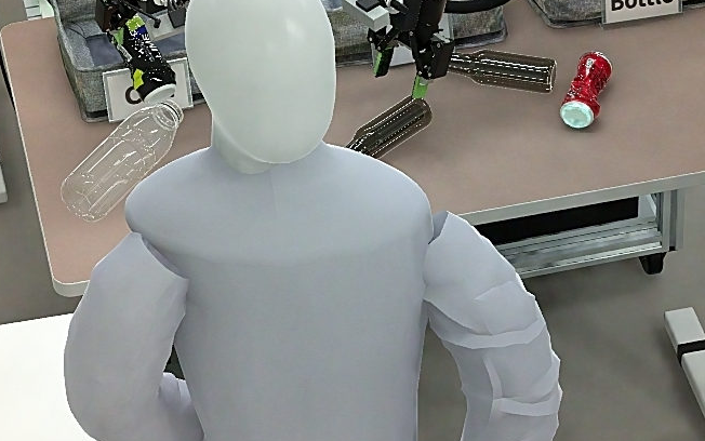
Tell me the distance from the viewpoint to the red crushed can near (596, 70). -> 14.6 feet
How far off is the bottle sign near (660, 0) from whoever took this picture? -> 15.0 feet
Okay, the point at (155, 438) versus the large clear plastic bottle near (118, 175): which one's closer to the camera? -> the point at (155, 438)
